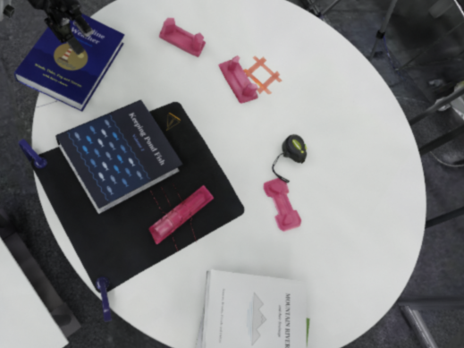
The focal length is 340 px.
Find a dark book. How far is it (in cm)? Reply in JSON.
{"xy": [106, 142], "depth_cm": 83.7}
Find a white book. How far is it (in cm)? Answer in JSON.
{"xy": [238, 302], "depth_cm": 76.3}
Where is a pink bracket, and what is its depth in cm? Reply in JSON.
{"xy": [181, 38], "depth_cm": 103.4}
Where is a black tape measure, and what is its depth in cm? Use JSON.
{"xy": [293, 152], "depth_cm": 98.4}
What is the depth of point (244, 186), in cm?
94.9
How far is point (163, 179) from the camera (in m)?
0.892
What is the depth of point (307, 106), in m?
1.091
